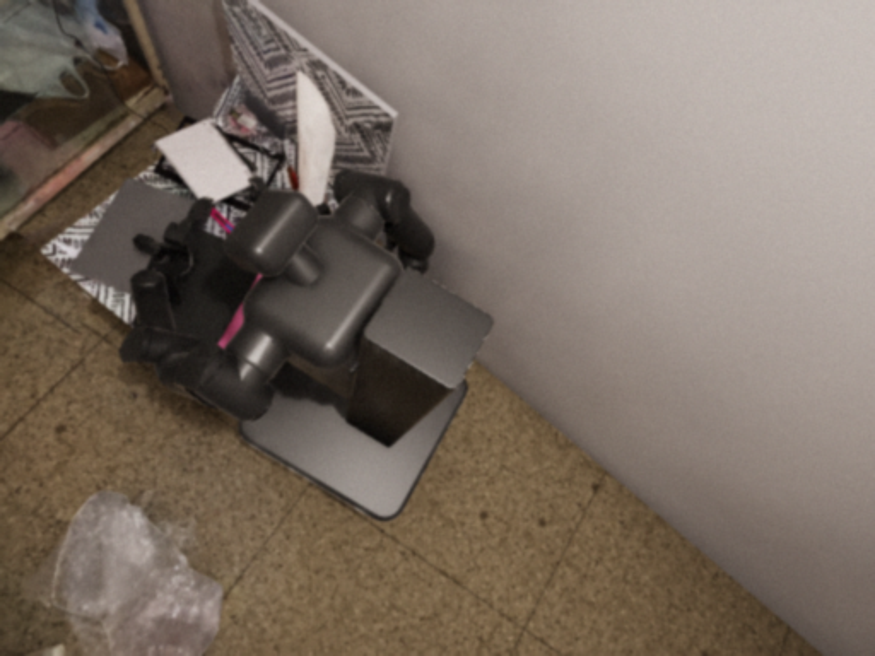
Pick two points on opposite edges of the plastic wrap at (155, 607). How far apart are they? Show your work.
Actual span ≈ 58.7 cm
Endpoints: (68, 530), (204, 650)
Span in pixels = √((204 - 68)² + (650 - 530)²) = 181 px
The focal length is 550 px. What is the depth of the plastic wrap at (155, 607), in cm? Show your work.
Distance from the camera = focal length · actual span / span in pixels = 550 · 58.7 / 181 = 178.4 cm
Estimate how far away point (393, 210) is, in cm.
107.7
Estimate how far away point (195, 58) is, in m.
1.960
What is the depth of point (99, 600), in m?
1.768
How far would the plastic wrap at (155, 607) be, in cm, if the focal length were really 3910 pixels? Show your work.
Distance from the camera = focal length · actual span / span in pixels = 3910 · 58.7 / 181 = 1268.0 cm
